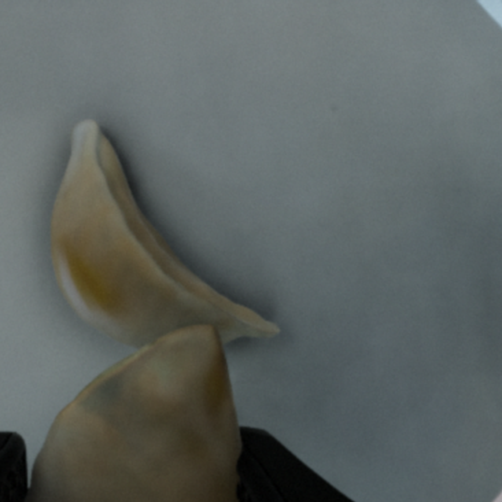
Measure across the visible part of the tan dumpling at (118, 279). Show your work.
True size: about 2.5 cm
Edge pixels: (78, 315), (164, 239)
Apparent size = sqrt((164 - 78)^2 + (315 - 239)^2) = 115 px
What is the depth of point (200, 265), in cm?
15.0
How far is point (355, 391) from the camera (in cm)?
15.9
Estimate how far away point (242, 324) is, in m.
0.126
